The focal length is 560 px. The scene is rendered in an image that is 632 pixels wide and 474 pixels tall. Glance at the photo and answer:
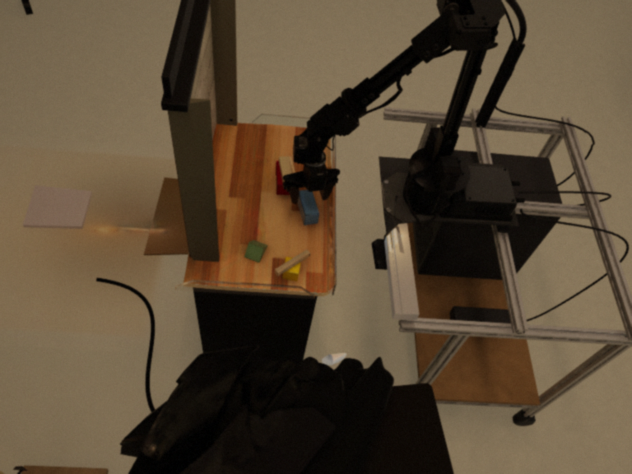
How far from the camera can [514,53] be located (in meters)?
1.076

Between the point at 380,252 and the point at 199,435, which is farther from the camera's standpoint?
the point at 380,252

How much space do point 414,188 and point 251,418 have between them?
472 mm

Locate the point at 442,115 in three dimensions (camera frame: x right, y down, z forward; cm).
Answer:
(28.6, -27.5, 127.4)

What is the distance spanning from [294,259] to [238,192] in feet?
0.670

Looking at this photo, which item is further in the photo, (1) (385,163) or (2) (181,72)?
(1) (385,163)

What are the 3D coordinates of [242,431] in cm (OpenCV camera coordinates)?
(-10.7, 28.3, 81.7)

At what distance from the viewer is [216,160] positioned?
1.105m

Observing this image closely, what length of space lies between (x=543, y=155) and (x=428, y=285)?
0.420 metres

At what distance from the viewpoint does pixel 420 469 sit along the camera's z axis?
2.848ft

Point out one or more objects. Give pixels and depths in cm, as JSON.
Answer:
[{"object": "blue block", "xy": [312, 218], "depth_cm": 102.5}, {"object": "green triangular block", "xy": [255, 248], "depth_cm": 98.0}, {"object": "long rectangular block", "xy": [278, 270], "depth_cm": 93.2}]

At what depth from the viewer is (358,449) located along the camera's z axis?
852 mm

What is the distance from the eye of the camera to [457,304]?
4.604 ft

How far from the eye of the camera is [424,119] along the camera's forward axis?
1273mm

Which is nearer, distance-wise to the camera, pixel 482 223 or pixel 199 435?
pixel 199 435

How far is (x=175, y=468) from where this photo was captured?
797mm

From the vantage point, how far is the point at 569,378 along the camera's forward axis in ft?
3.867

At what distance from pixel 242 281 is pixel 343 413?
0.901ft
